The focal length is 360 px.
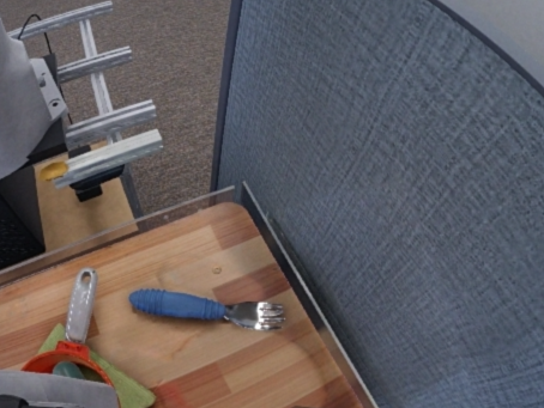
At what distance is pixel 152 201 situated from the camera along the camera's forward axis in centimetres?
94.8

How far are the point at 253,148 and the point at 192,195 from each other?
2.109 ft

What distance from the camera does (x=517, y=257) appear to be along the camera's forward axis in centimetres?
14.6

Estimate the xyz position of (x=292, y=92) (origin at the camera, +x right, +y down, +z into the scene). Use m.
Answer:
(0.017, -0.088, 0.271)

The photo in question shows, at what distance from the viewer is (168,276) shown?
30.3 cm

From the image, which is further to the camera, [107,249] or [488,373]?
[107,249]

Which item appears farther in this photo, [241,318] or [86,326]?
[241,318]

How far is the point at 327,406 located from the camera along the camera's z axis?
10.19 inches

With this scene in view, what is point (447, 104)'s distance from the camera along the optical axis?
6.21 inches

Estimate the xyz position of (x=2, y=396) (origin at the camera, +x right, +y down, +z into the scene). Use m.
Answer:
(-0.100, 0.072, 0.092)

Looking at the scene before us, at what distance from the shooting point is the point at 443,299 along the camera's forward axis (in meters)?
0.20

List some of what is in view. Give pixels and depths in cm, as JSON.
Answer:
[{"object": "fork", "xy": [177, 303], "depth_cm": 27.5}, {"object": "red pot", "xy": [80, 287], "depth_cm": 24.7}]

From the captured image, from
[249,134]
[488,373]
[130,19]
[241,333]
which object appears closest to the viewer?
[488,373]

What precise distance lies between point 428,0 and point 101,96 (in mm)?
450

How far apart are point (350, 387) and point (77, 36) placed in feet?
5.70

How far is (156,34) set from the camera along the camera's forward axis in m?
1.41

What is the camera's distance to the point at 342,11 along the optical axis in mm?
194

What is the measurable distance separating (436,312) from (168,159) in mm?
947
